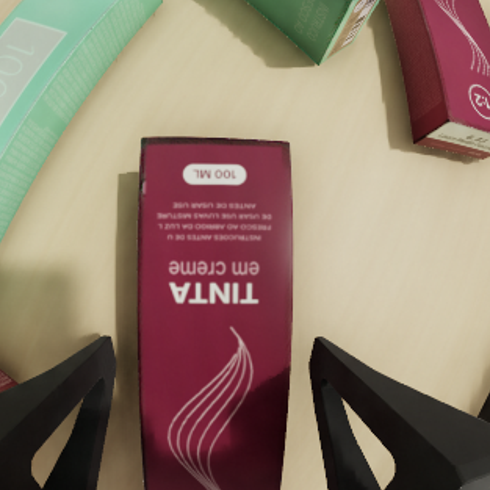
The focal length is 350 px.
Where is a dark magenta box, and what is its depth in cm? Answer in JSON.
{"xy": [215, 475], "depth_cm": 10.2}
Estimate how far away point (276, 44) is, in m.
0.139
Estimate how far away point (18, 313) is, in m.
0.134
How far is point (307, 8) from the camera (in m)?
0.113
